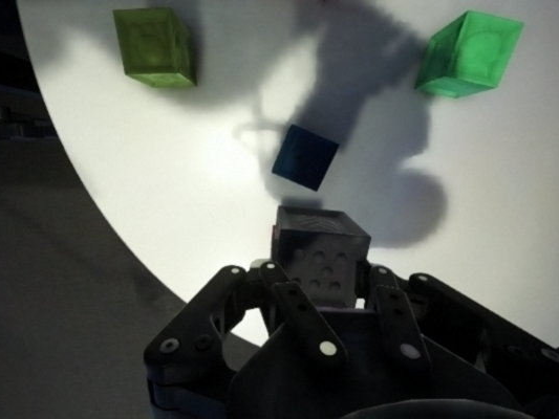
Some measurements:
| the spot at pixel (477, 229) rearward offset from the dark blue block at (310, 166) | 77 millimeters |
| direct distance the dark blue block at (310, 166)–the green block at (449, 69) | 157 millimeters |
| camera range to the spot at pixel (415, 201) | 313 millimeters |
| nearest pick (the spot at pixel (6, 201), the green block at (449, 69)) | the green block at (449, 69) |
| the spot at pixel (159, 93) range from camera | 274 millimeters |
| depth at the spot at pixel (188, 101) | 276 millimeters |
